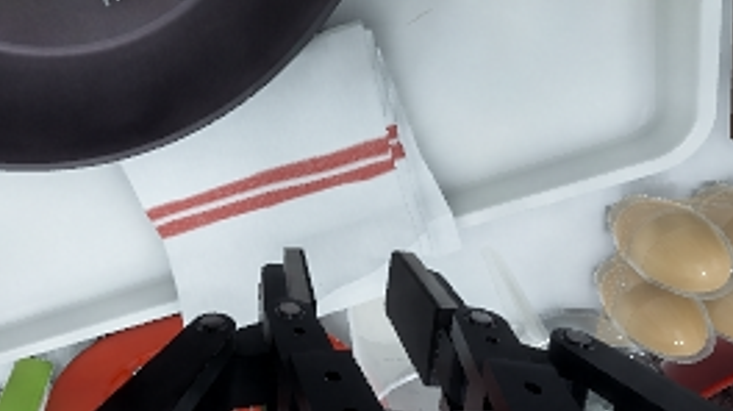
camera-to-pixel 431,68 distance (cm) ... 29
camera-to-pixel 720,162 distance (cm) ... 39
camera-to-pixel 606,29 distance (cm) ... 31
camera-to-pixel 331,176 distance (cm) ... 29
